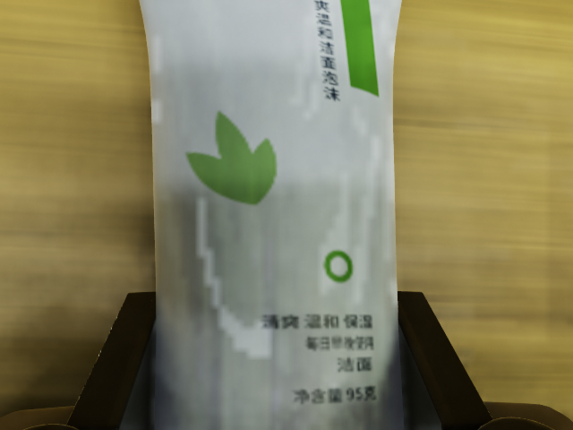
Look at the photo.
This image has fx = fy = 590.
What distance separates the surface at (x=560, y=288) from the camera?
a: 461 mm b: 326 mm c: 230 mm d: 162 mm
d
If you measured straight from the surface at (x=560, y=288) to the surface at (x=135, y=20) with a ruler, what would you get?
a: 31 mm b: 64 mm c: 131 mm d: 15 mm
c
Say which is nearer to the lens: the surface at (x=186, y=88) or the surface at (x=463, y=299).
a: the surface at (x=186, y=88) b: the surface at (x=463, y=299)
a
